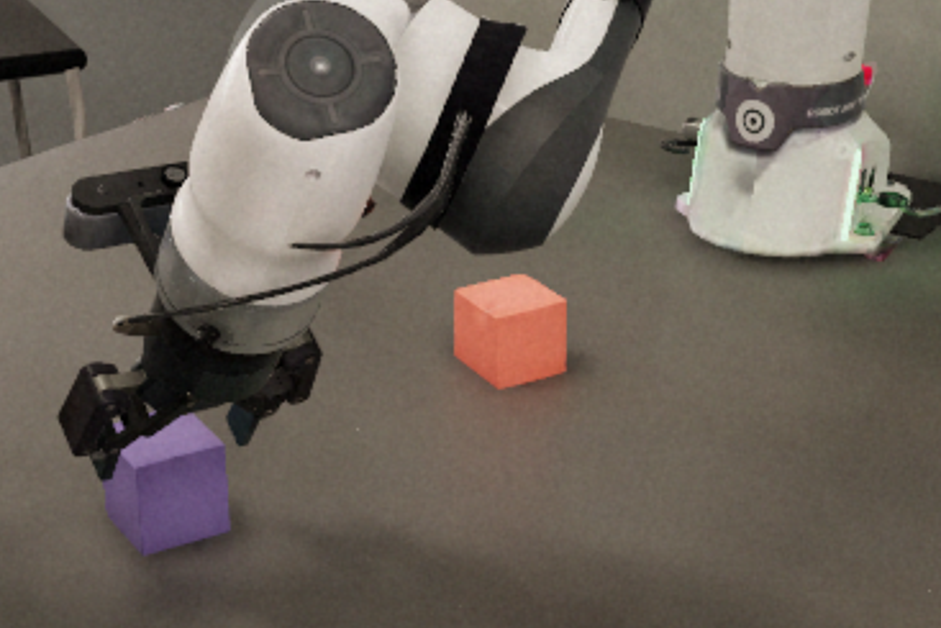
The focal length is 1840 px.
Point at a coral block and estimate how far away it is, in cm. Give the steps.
Pixel: (506, 334)
Endpoints: (454, 331), (566, 331)
Size in pixels = 566 − 454 = 112 px
Physical size ≈ 8.4 cm
Distance from the camera = focal length × physical size / size in pixels = 1840 × 8.4 / 112 = 138.0 cm
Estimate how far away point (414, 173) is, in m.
0.90
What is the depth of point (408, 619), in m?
1.08
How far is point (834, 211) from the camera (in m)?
1.52
